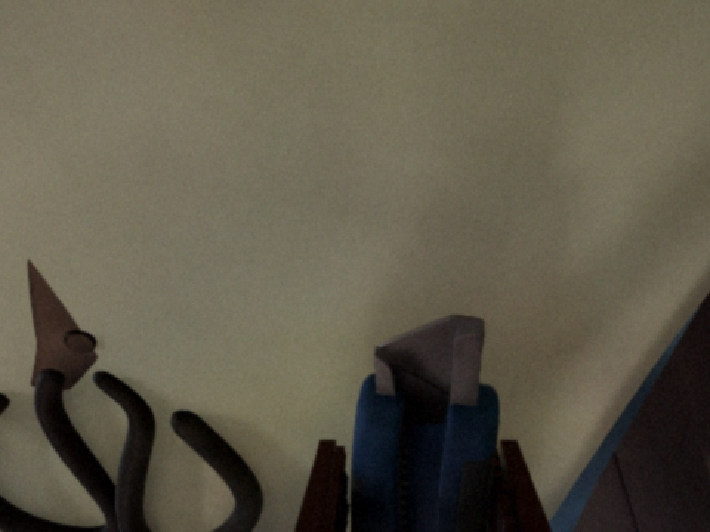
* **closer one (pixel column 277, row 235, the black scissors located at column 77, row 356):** pixel column 277, row 235
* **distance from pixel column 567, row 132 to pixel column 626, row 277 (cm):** 4
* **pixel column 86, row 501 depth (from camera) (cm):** 23
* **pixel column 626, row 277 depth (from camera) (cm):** 15
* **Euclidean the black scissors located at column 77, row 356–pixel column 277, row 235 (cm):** 7
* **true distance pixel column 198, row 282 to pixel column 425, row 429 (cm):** 6
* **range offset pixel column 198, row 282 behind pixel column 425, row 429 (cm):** 2
